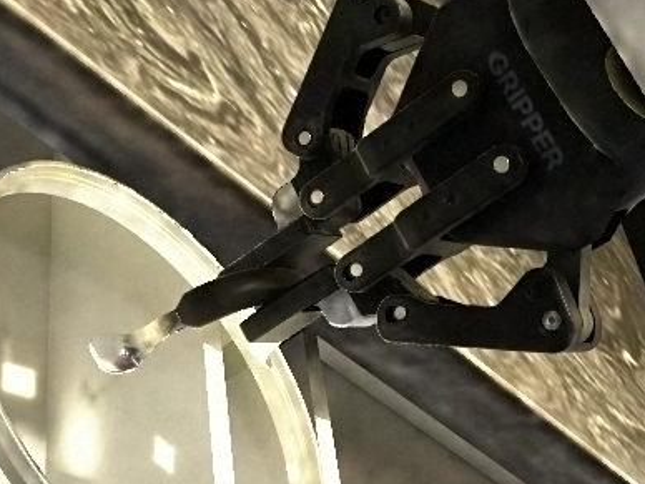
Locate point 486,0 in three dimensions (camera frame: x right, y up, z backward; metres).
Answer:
(0.047, 0.069, -0.408)

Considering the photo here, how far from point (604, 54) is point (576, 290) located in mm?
69

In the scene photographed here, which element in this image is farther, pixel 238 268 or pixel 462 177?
pixel 238 268

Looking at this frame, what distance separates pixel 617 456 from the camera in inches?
29.37

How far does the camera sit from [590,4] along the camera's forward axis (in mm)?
304

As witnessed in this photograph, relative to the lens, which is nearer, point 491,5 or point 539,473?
point 491,5

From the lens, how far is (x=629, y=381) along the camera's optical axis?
0.837 m

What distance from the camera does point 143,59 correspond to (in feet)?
1.815

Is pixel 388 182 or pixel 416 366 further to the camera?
pixel 416 366

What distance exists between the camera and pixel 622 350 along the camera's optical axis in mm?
863

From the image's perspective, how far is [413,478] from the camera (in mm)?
957

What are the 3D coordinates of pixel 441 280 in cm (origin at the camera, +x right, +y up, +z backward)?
(5.7, -1.8, -68.1)

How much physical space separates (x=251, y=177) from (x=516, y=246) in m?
0.190

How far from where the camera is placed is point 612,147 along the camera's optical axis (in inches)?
14.69

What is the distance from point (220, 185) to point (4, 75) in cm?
9.7

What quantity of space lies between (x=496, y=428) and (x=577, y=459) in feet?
0.180

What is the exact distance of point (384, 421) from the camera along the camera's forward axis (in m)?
0.969
